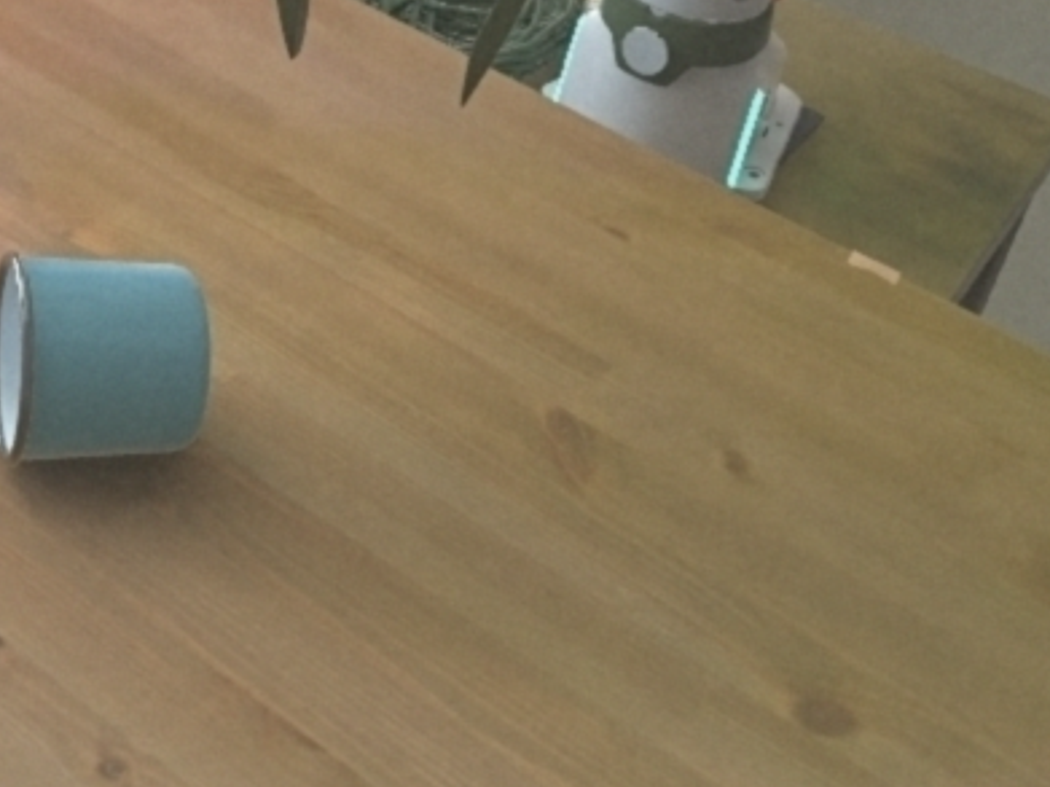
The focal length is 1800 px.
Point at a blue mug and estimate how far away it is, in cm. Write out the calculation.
Pixel: (143, 342)
Endpoints: (99, 261), (99, 455)
Size in pixels = 455 − 261 = 194 px
Physical size ≈ 8.1 cm
Distance from the camera = focal length × physical size ÷ size in pixels = 1800 × 8.1 ÷ 194 = 75.2 cm
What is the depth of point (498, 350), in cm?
87.7
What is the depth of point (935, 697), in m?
0.74
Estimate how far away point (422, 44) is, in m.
1.11
